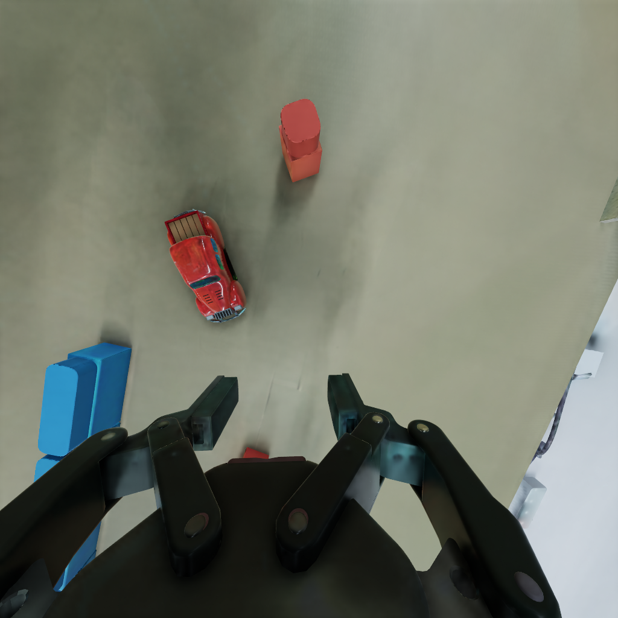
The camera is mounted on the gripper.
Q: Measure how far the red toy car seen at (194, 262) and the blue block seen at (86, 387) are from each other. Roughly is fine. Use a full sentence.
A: From the red toy car seen at (194, 262) to the blue block seen at (86, 387) it is 16cm.
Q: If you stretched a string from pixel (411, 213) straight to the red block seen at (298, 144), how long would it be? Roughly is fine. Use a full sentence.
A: The red block seen at (298, 144) lies at a distance from pixel (411, 213) of about 15cm.
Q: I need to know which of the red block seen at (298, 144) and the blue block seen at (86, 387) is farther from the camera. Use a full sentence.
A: Depth comparison of the red block seen at (298, 144) and the blue block seen at (86, 387): the farther is the blue block.
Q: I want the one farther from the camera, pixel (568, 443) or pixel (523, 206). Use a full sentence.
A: Of pixel (568, 443) and pixel (523, 206), the more remote from the camera is pixel (568, 443).
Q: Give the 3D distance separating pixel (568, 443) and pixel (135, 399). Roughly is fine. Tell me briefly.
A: Straight-line distance, pixel (568, 443) to pixel (135, 399): 68cm.
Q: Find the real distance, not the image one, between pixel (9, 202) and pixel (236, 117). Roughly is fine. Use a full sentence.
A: The real-world distance between pixel (9, 202) and pixel (236, 117) is approximately 26cm.
